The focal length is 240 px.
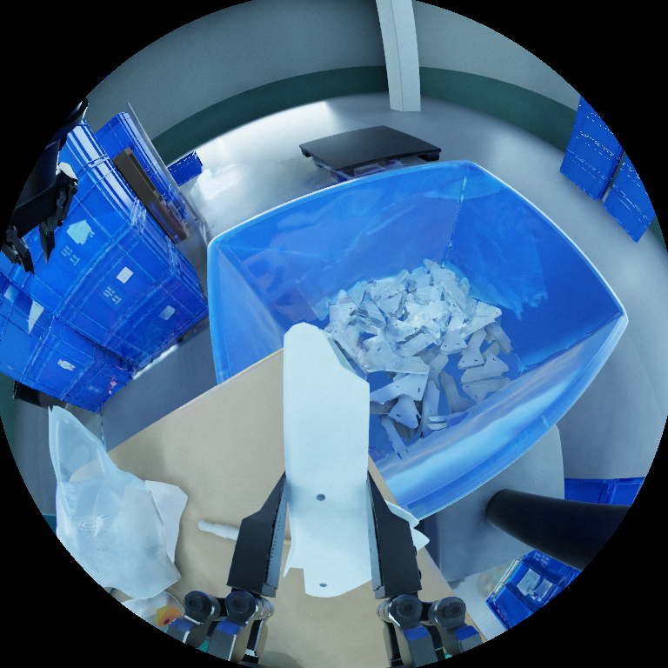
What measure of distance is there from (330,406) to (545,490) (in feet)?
3.052

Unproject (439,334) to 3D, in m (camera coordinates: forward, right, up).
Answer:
(0.527, 0.252, -0.001)

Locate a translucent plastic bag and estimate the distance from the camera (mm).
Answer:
(132, 507), 146 mm

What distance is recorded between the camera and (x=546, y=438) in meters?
0.515

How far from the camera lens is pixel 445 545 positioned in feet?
1.469

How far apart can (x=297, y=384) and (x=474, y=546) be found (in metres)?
0.840

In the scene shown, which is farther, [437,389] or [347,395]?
[437,389]

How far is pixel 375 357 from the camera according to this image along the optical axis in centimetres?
50.5

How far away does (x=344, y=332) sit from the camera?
1.870 feet

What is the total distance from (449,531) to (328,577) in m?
0.700

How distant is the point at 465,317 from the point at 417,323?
19.4 centimetres

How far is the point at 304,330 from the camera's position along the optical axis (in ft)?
0.293

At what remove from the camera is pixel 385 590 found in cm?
3.7

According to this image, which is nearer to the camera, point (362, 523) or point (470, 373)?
point (362, 523)

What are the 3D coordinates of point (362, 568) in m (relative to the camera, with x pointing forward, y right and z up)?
(0.076, 0.014, -0.116)

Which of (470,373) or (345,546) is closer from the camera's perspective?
(345,546)

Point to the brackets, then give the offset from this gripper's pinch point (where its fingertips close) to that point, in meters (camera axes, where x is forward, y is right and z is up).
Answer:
(397, 359), offset (0.394, 0.137, 0.005)

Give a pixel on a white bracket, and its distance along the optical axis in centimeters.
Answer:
[310,418], 8.5 centimeters

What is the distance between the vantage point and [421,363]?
0.469 meters

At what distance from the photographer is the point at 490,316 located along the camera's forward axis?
545mm
